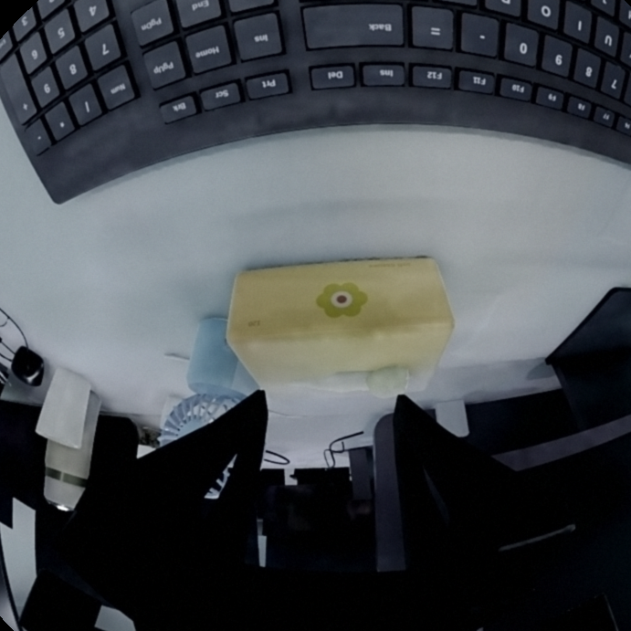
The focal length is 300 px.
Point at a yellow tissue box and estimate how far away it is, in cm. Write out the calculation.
Location: (289, 311)
Edge pixels: (226, 335), (454, 325)
Apparent size = √((454 - 226)² + (335 - 325)²) = 228 px
True size ≈ 12.5 cm
Depth = focal length × true size / apparent size = 300 × 12.5 / 228 = 16.4 cm
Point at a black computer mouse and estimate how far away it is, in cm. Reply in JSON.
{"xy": [28, 373], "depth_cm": 27.0}
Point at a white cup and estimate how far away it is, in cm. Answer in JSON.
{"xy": [59, 404], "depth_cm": 27.7}
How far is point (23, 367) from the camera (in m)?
0.259
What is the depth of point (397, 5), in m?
0.057
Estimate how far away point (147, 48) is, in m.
0.062
